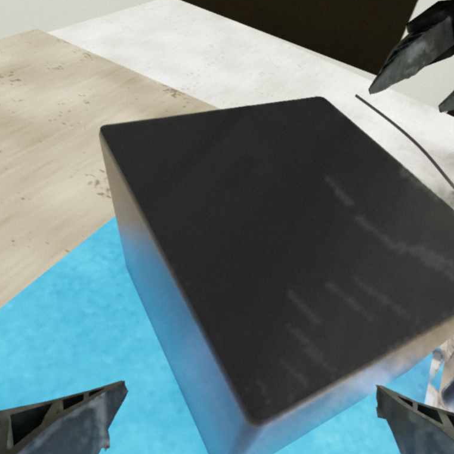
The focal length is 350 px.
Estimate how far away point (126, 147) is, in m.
0.195
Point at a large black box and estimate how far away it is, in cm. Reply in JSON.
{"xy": [235, 212], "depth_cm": 17.7}
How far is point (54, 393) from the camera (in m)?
0.238
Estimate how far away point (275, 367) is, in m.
0.130
